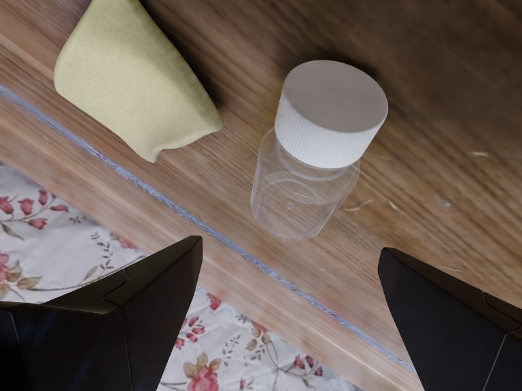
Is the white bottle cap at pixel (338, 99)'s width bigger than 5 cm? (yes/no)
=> No
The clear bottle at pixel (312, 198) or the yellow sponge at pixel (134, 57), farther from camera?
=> The yellow sponge
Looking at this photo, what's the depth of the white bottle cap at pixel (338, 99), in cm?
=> About 10.2 cm
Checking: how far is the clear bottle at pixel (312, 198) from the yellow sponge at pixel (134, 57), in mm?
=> About 113 mm
